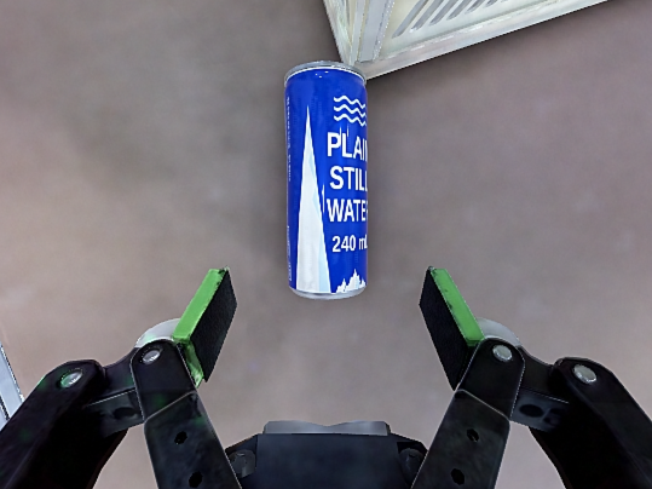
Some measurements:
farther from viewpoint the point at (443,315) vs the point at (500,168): point at (500,168)
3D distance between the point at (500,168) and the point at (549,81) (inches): 2.8
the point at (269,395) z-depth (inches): 8.7
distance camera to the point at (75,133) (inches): 8.0
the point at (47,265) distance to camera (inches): 8.4
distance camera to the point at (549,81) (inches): 7.7
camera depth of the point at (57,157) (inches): 8.1
